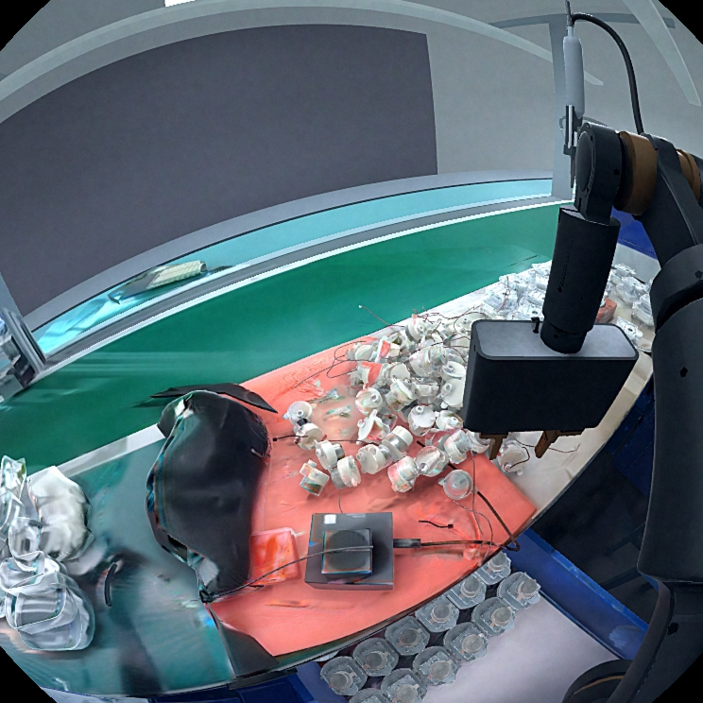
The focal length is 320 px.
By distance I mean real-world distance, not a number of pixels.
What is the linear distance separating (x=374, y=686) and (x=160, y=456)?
48.7 centimetres

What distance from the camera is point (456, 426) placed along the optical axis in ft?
1.121

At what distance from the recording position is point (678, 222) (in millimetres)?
80

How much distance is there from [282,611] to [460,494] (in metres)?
0.210

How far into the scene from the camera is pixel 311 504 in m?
0.320

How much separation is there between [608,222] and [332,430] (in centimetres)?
36.3

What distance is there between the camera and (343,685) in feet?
0.891

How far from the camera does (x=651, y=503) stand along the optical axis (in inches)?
2.44

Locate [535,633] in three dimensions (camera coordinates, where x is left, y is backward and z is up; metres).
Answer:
(-0.310, -0.323, -0.480)

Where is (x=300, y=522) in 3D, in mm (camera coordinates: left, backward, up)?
(54, -304, -182)

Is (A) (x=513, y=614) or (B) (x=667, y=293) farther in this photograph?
(A) (x=513, y=614)

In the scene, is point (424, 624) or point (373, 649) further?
point (424, 624)

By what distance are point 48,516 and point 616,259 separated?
1.299m

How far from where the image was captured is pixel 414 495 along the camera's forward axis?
0.314 meters

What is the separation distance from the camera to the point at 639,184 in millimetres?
102

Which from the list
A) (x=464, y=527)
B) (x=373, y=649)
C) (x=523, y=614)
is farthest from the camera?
(x=523, y=614)

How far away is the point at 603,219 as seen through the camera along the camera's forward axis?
131 millimetres
